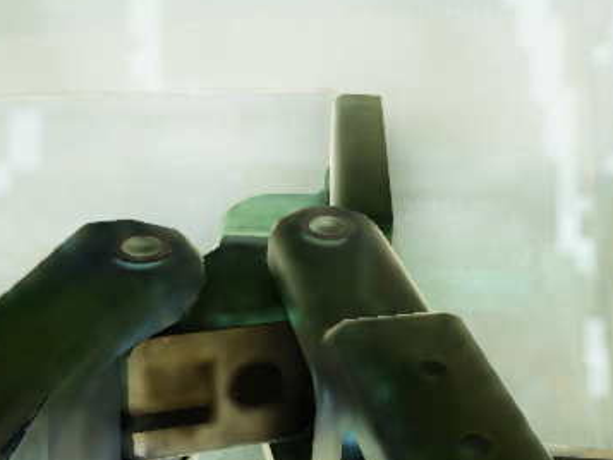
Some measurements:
[INFO] the surface at <466, 141> camera depth: 16.6 cm.
[INFO] the surface at <133, 411> vs the surface at <440, 236> farther: The surface at <440, 236>.
[INFO] the surface at <395, 309> depth (from camera): 10.8 cm.
[INFO] direct distance the surface at <598, 338>–the surface at <466, 141>: 3.3 cm.
[INFO] the surface at <598, 338> z distance from camera: 15.3 cm.
[INFO] depth of the surface at <471, 266>: 15.9 cm.
[INFO] measured depth of the surface at <43, 306>: 10.6 cm.
